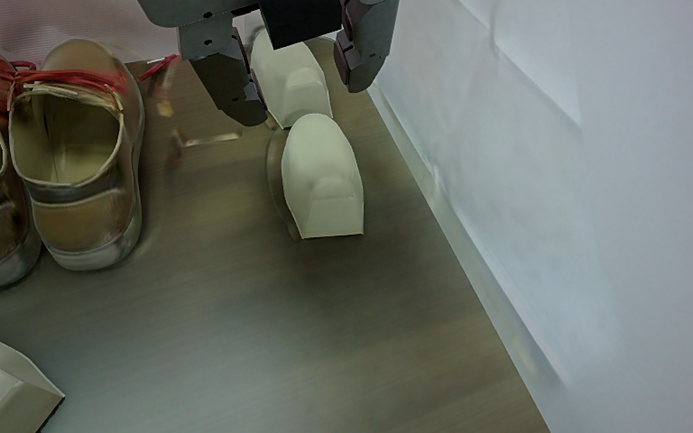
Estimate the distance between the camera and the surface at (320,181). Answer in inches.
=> 19.7 in.
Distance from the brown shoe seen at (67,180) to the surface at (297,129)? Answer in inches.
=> 8.5 in.
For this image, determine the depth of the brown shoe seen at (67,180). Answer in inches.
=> 19.9 in.
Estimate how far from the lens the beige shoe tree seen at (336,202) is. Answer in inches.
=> 19.5 in.
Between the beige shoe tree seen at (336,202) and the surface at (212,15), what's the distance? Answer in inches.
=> 8.8 in.
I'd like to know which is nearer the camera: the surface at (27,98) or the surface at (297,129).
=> The surface at (27,98).
